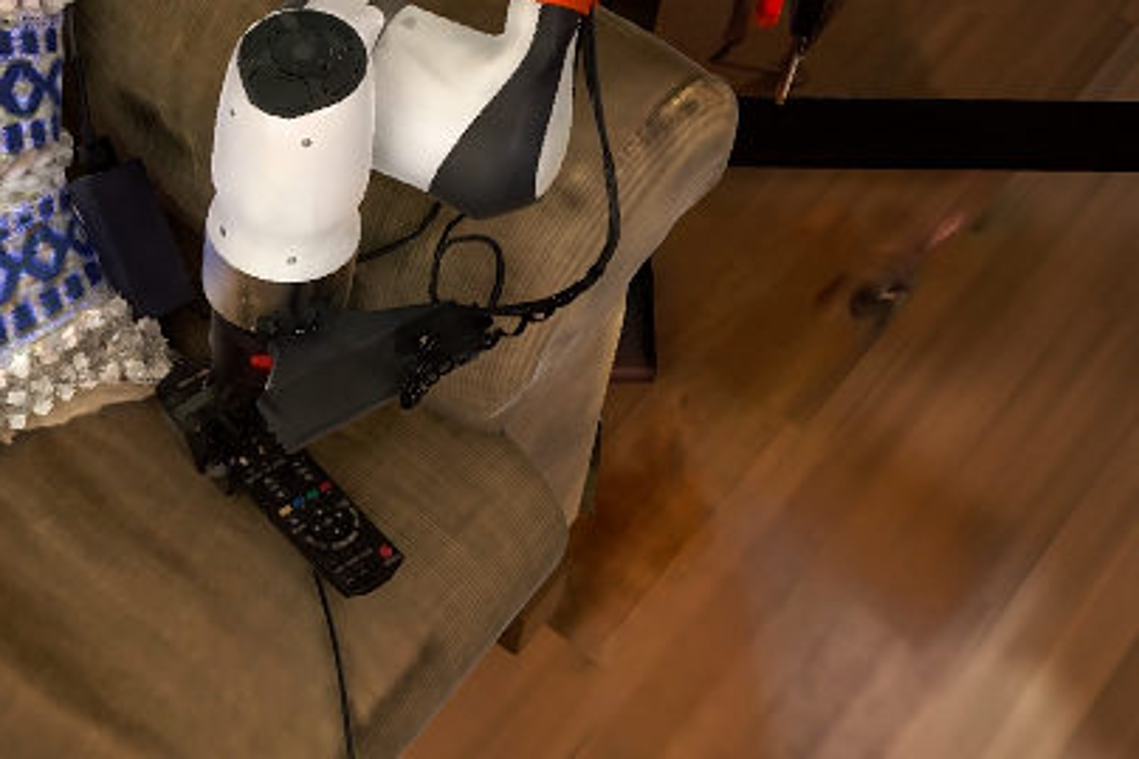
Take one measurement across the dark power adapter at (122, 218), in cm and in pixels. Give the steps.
True size ≈ 14.5 cm
Opposite edges: (88, 130), (165, 324)
Size in pixels = sqrt((165 - 88)^2 + (324 - 130)^2) = 209 px
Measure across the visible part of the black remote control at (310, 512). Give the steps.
True size ≈ 4.9 cm
Opposite edges: (285, 537), (338, 487)
Size in pixels = sqrt((338 - 285)^2 + (537 - 487)^2) = 73 px
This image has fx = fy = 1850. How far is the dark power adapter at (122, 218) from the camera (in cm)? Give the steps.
Depth = focal length * true size / size in pixels = 1850 * 14.5 / 209 = 128.3 cm
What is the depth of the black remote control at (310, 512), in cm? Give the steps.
Depth = focal length * true size / size in pixels = 1850 * 4.9 / 73 = 124.2 cm
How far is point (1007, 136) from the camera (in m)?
1.95
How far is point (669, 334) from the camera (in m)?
1.93
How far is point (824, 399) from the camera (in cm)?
189.7
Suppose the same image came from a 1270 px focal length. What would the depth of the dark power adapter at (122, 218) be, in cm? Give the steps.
Depth = focal length * true size / size in pixels = 1270 * 14.5 / 209 = 88.1 cm
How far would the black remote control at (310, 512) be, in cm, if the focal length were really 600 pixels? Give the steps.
Depth = focal length * true size / size in pixels = 600 * 4.9 / 73 = 40.3 cm
